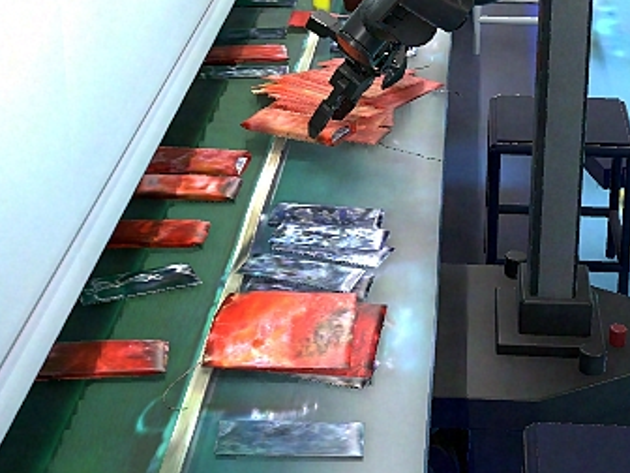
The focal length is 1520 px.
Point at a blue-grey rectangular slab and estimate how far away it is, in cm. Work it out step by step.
Pixel: (257, 443)
Opposite edges: (217, 438), (363, 438)
Size in pixels = 363 − 217 = 146 px
Physical size ≈ 19.2 cm
Distance = focal length × physical size / size in pixels = 1520 × 19.2 / 146 = 199.9 cm
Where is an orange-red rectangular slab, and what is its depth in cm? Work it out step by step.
Pixel: (242, 321)
Opposite edges: (210, 328), (354, 331)
Size in pixels = √((354 − 210)² + (331 − 328)²) = 144 px
Physical size ≈ 21.2 cm
Distance = focal length × physical size / size in pixels = 1520 × 21.2 / 144 = 223.8 cm
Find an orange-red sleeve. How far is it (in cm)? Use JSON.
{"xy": [284, 124], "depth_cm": 291.4}
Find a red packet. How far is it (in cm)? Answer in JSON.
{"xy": [96, 359], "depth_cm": 216.6}
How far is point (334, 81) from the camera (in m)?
2.810
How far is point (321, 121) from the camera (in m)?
2.818
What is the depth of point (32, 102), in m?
1.330
